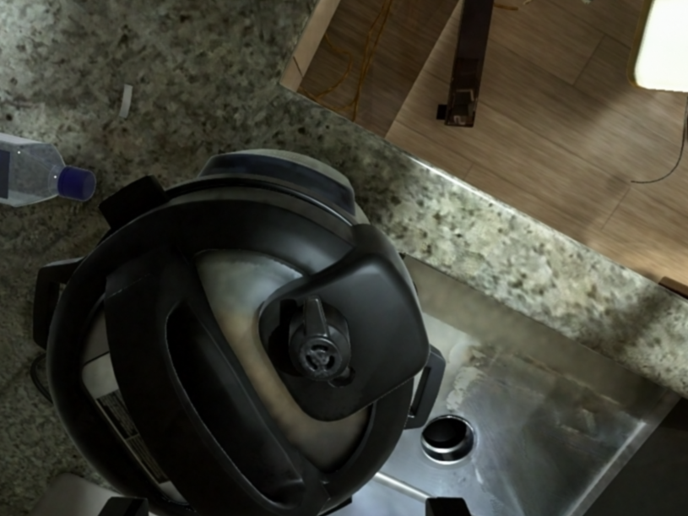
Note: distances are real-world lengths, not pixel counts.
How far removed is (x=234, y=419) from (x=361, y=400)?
0.070 m

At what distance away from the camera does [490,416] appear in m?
0.730

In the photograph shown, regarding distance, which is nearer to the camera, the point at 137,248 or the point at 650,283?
the point at 137,248

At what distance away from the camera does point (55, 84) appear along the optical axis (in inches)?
16.34

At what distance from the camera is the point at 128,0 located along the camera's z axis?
0.397 meters

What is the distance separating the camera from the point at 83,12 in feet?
1.305

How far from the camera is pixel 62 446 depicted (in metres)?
0.535

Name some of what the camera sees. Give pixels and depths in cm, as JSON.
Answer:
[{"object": "cooker lid", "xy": [212, 390], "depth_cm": 23.4}]

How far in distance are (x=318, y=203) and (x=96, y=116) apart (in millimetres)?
304

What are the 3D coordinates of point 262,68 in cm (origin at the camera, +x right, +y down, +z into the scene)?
(-8.1, -18.7, 42.1)

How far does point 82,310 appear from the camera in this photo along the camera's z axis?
9.29 inches

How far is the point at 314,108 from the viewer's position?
43.4cm

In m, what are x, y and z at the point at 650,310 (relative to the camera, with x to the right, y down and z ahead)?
(0.337, 0.057, 0.513)

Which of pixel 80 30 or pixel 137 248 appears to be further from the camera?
pixel 80 30

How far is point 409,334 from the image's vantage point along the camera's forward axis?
0.792ft

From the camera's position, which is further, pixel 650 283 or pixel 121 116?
pixel 650 283

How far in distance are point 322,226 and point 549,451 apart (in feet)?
2.285

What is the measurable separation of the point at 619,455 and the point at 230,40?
84.0 centimetres
